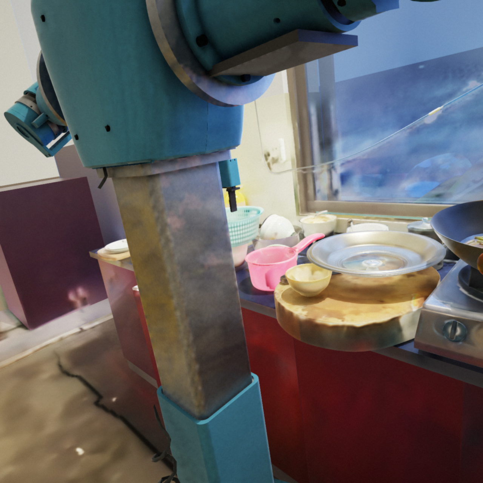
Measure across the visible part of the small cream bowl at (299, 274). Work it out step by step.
Real size ~ 11.2 cm
Edges: (286, 270), (326, 287)
Size in pixels = sqrt((326 - 286)**2 + (287 - 270)**2) = 43 px
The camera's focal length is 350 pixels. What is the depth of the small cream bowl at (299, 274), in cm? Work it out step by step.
Depth = focal length * real size / size in pixels = 350 * 11.2 / 43 = 91.2 cm
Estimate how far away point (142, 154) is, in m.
0.411
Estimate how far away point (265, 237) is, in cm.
144.8
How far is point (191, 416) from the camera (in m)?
0.573
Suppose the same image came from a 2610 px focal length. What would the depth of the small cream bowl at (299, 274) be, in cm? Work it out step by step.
Depth = focal length * real size / size in pixels = 2610 * 11.2 / 43 = 679.8 cm
